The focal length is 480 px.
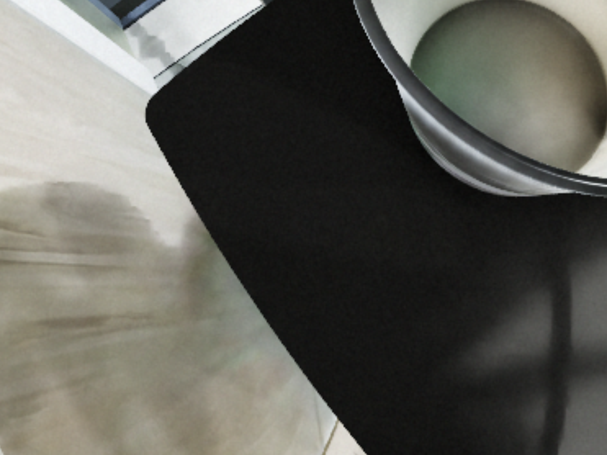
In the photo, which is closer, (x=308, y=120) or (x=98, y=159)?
(x=308, y=120)

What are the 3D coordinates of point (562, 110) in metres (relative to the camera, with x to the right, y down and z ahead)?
(0.067, -0.031, 0.109)

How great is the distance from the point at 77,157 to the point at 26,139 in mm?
114

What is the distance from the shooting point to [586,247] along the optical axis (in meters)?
0.109

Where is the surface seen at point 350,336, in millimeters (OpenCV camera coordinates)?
(12, 29, 124)

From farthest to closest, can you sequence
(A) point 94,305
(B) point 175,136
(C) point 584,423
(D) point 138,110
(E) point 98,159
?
(D) point 138,110 → (E) point 98,159 → (A) point 94,305 → (B) point 175,136 → (C) point 584,423

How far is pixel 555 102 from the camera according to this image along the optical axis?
109 mm

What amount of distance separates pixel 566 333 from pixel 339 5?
0.112 metres

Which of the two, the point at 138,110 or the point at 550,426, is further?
the point at 138,110

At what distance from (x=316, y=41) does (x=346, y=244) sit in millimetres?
58

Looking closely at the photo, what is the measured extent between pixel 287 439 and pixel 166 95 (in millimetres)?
735

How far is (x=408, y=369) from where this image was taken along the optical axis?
121mm

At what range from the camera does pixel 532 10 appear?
11.1cm

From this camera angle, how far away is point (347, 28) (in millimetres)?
127

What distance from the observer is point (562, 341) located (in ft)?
0.362

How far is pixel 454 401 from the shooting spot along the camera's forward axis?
0.385 ft

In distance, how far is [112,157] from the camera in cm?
77.8
